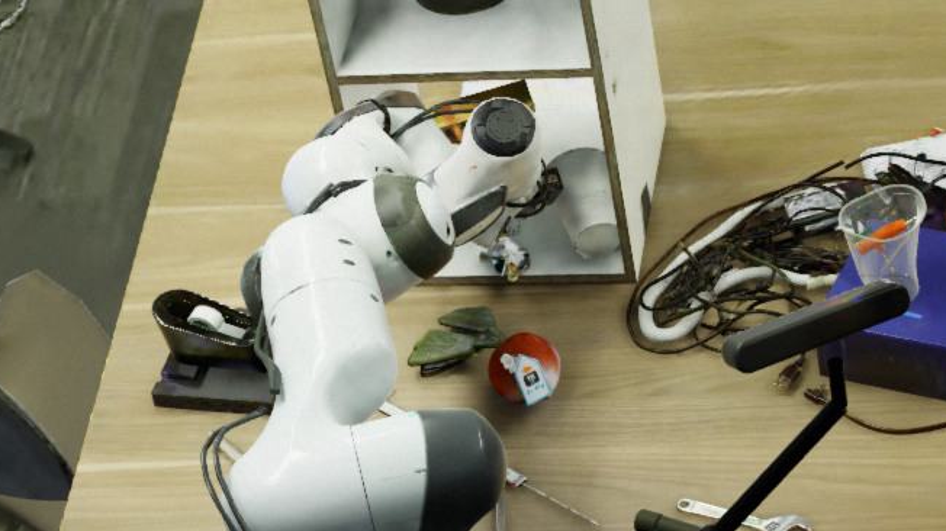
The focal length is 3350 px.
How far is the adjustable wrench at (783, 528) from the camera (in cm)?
358.5
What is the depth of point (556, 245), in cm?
389.6
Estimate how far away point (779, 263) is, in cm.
381.1
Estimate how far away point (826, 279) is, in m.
3.78
